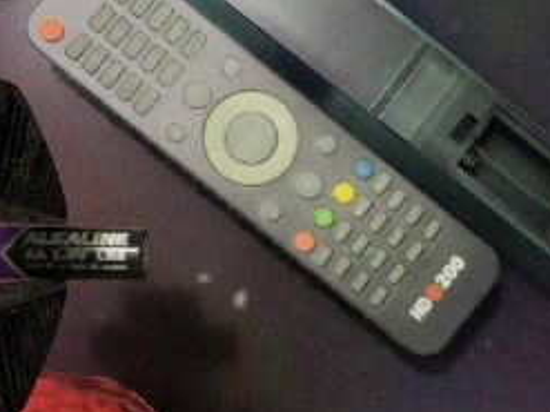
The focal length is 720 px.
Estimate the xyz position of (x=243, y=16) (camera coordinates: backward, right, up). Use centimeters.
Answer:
(-26.3, -1.1, 6.7)

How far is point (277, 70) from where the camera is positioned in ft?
0.889

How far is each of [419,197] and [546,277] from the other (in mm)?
61

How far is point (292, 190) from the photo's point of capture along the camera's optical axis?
25.6cm

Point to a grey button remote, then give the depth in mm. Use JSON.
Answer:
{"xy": [368, 232], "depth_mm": 254}

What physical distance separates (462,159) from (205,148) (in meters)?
0.097

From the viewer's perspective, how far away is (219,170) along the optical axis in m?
0.255

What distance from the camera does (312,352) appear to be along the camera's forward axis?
0.276 meters

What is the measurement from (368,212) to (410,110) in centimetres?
4.0

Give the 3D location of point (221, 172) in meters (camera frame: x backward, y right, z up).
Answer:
(-0.255, -0.019, 0.011)

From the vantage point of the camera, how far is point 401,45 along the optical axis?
26.3 centimetres

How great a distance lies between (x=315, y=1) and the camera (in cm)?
26.4

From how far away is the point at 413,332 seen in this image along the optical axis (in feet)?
0.821

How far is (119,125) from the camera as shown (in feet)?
0.917
